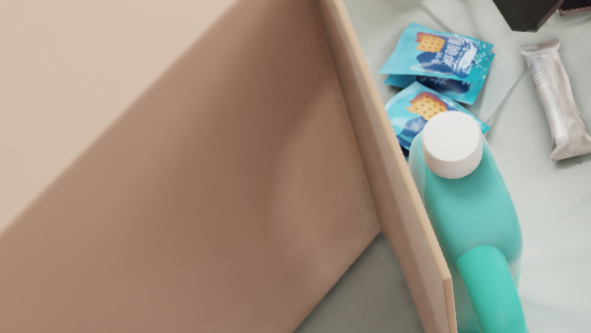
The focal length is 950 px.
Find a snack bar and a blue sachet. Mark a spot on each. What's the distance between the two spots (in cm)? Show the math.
Snack bar: at (545, 75), depth: about 100.9 cm
Blue sachet: at (441, 50), depth: about 100.7 cm
Gap across the image: about 11.3 cm
Depth gap = 100.9 - 100.7 = 0.2 cm
Straight-line distance = sqrt(gap across the image^2 + depth gap^2) = sqrt(11.3^2 + 0.2^2) = 11.3 cm
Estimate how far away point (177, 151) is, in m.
0.57
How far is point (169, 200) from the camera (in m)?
0.59
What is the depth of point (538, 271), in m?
0.94
